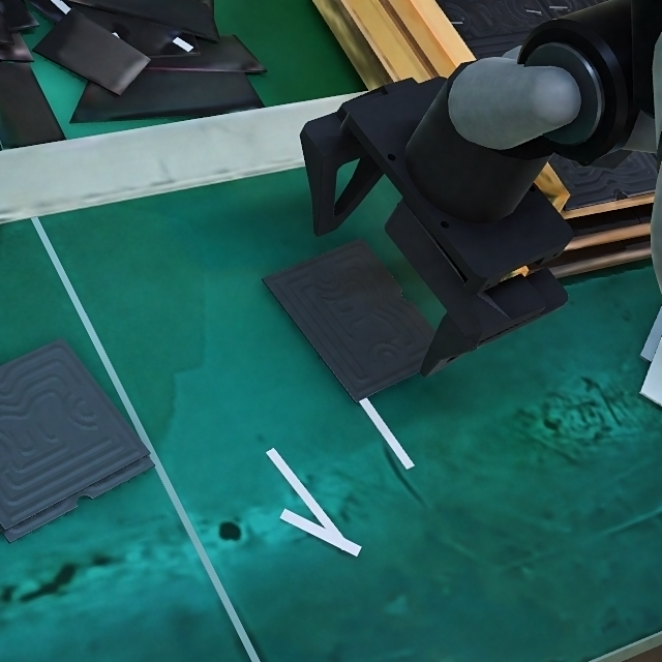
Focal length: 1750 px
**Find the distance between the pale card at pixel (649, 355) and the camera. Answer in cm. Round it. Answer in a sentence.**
The camera's distance to the pale card at pixel (649, 355) comes out to 94 cm.

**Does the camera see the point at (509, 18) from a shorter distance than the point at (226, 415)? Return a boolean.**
false

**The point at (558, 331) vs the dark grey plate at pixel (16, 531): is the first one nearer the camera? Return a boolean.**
false

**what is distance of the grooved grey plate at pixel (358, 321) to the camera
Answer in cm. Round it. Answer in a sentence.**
The distance from the camera to the grooved grey plate at pixel (358, 321) is 88 cm.

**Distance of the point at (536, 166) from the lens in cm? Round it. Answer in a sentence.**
The camera is separated from the point at (536, 166) by 75 cm.

